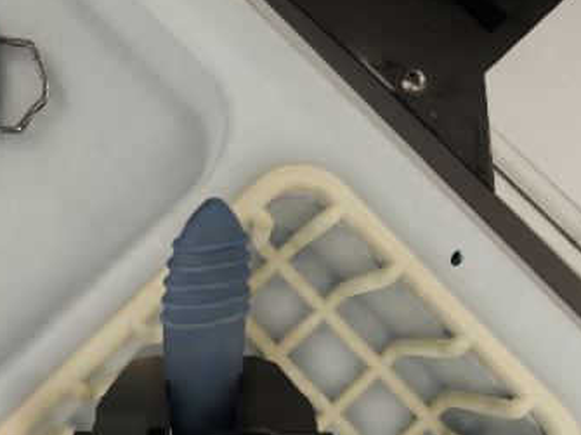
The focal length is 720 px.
Say which is nearer to the lens: point <210, 70> or point <186, 269>. Format: JSON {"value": "point <186, 269>"}
the depth at point <384, 196> (centimeters)? Format: JSON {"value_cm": 23.6}
Is point <2, 318> nearer than 13 centimetres to the camera or not? Format: JSON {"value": false}
How far from point <189, 146> is point <186, 269> (centimeters)? Format: JSON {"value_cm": 12.6}
How far off is point <278, 311> from whoever took this picture (centimeters)? Format: JSON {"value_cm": 27.8}
Let me know the depth of point <75, 205>. Use centimeters. Format: JSON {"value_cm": 27.9}
Tell me how far it is between point <384, 196> and point <278, 311>. Use centimeters. Format: JSON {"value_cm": 6.9}
